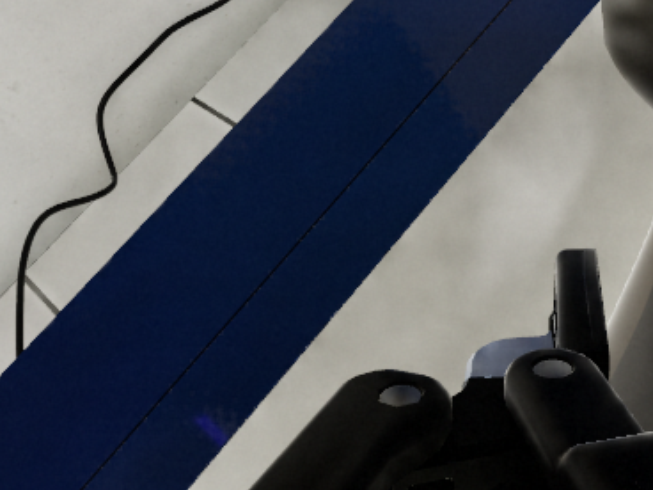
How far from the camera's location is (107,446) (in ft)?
0.752

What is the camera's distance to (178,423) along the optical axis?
0.725 ft

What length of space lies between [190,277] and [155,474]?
0.048 meters

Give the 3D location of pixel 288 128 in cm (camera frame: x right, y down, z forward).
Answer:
(-0.9, -3.0, 25.6)

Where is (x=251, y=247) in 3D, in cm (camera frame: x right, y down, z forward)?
(-1.6, 0.0, 23.9)

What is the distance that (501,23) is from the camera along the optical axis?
234 millimetres

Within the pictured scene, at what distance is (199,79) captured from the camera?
3.021 ft

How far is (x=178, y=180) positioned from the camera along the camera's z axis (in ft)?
2.846

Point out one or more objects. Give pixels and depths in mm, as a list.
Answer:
- black power cord (116, 86): 833 mm

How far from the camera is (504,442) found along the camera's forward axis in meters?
0.117

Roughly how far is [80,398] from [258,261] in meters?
0.049

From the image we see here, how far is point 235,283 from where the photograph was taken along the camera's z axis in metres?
0.235

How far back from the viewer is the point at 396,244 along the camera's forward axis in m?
0.215
